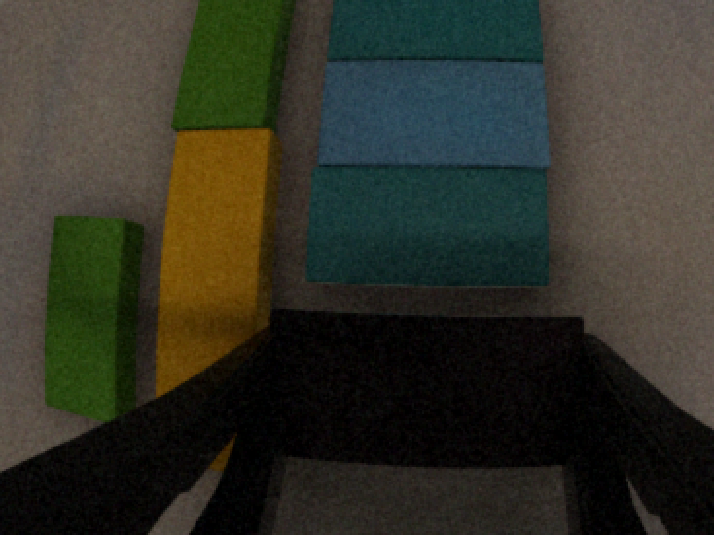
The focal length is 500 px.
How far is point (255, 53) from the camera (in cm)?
13.9
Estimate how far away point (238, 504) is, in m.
0.077
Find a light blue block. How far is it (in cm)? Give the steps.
Position in the image: (360, 125)
Edges: (321, 112), (546, 116)
Size in the image = √((546 − 321)² + (116 − 112)²) = 225 px
True size ≈ 6.2 cm
Distance = focal length × true size / size in the image = 500 × 6.2 / 225 = 13.8 cm
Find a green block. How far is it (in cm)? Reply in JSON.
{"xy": [96, 320], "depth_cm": 12.4}
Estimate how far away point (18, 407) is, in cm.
13.1
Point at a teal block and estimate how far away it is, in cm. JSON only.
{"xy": [460, 8], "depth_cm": 13.9}
